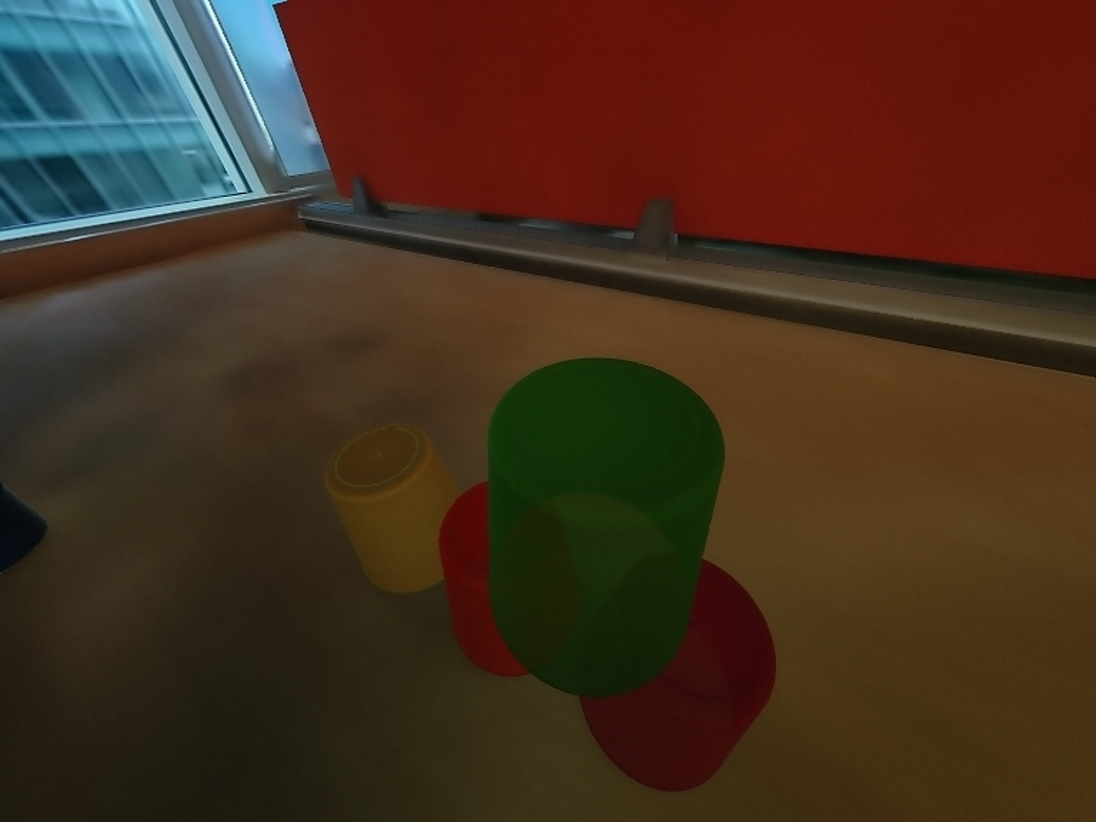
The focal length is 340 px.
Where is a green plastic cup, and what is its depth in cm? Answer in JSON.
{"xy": [614, 524], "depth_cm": 6.2}
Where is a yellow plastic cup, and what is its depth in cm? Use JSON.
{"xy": [387, 471], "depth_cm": 17.5}
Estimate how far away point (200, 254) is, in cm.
76.8
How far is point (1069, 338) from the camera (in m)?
0.358
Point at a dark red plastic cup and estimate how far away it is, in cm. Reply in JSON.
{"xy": [701, 689], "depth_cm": 10.6}
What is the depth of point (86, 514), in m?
0.260
